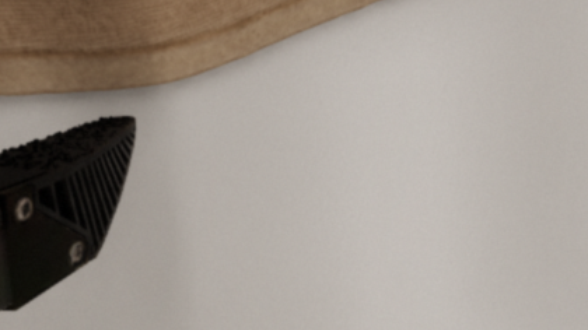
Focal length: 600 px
<question>Point (259, 158) closer than 6 in to the fingertips? (Y/N)</question>
<answer>Y</answer>
<question>Is point (494, 188) right of the gripper or left of it? Answer in a sentence.</question>
<answer>Pretty sure it's right.</answer>
<question>As viewed from the wrist camera, by how much is point (494, 188) above or below the gripper's line? Give it in inches. Answer in a sentence.</question>
<answer>I'd say 3.2 in down.</answer>
